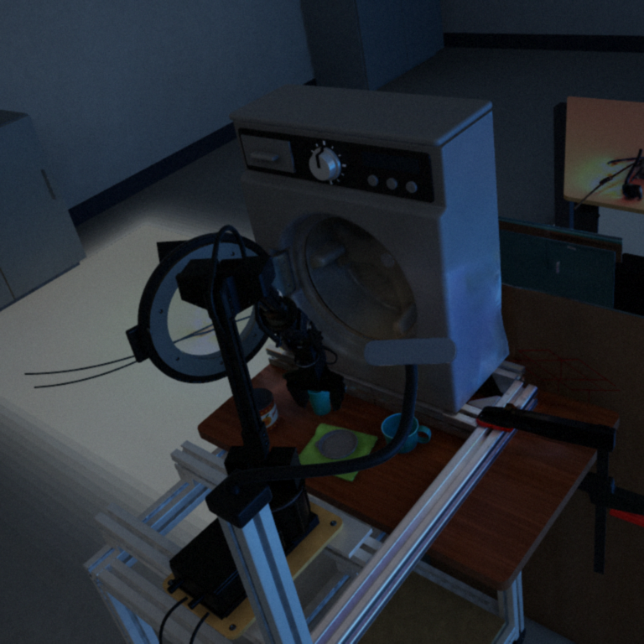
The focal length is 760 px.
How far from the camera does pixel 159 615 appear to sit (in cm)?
104.5

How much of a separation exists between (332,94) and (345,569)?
701 mm

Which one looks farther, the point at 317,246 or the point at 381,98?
the point at 317,246

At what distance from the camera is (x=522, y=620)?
1610 mm

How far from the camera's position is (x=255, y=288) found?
84.9cm

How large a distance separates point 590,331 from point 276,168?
54.8 centimetres

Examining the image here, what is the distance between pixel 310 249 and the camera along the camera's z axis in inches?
50.53

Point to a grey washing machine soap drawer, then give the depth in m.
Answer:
(258, 146), 1.161 m

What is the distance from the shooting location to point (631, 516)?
1.116 meters

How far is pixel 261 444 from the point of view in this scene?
37.09 inches

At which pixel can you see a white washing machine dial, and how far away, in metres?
(323, 164), 1.071 metres

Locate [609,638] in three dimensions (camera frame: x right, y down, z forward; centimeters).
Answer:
(59.3, 65.4, 156.9)

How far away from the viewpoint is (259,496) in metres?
0.709

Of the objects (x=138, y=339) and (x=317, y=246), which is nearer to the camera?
(x=138, y=339)

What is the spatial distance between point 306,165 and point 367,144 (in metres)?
0.127

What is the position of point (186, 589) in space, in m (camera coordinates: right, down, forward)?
(-0.171, 0.338, 0.960)

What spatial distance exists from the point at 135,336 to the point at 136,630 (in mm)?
474

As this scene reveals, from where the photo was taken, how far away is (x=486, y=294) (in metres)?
1.155

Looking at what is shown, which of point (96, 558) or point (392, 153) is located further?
point (96, 558)
